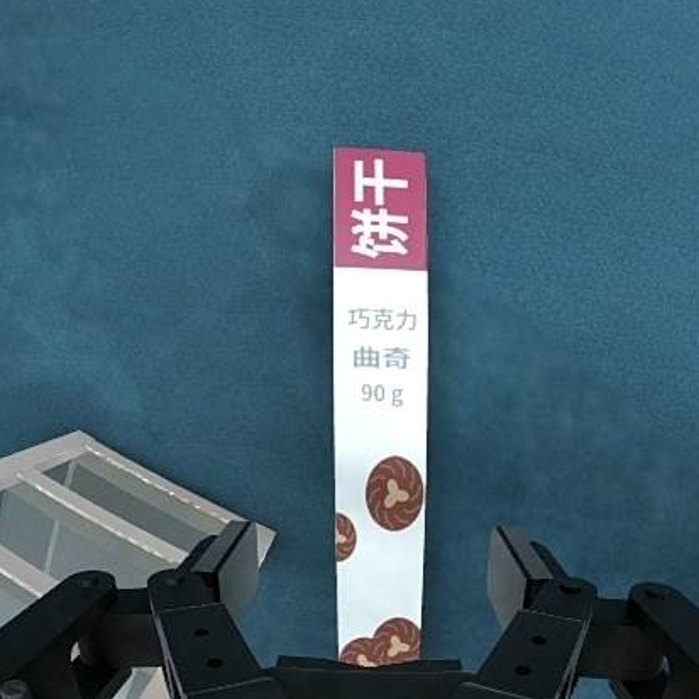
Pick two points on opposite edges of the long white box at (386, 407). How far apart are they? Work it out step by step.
True span ≈ 4.1 cm
Opposite edges: (333, 407), (426, 407)
Span in the image = 426 − 333 = 93 px
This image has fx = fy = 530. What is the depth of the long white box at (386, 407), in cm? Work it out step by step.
Depth = focal length × true span ÷ span in the image = 530 × 4.1 ÷ 93 = 23.4 cm
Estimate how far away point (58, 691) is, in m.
0.07
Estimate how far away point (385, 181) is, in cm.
22.0
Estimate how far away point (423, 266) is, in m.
0.23
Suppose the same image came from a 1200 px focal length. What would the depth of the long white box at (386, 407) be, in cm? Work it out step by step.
Depth = focal length × true span ÷ span in the image = 1200 × 4.1 ÷ 93 = 52.9 cm
